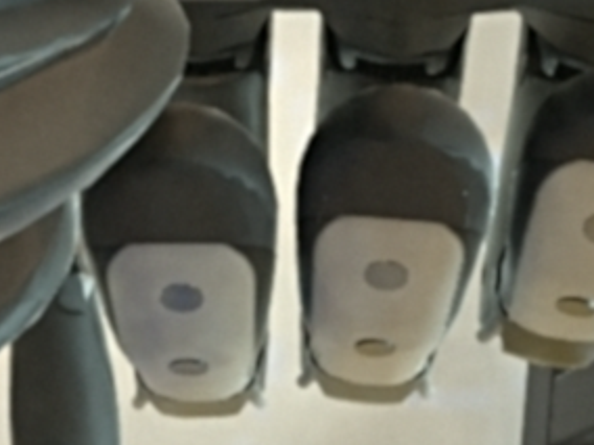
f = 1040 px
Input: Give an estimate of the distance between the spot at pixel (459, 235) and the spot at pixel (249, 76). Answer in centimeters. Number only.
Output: 3.8
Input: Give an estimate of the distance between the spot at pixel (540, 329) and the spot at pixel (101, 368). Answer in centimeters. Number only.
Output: 5.7
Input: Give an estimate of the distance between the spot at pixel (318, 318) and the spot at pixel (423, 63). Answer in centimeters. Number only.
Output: 4.4
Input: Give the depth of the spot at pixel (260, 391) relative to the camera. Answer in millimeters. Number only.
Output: 96
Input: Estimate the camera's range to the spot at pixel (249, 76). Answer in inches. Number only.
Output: 4.0
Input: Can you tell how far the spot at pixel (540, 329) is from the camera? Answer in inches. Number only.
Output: 3.4
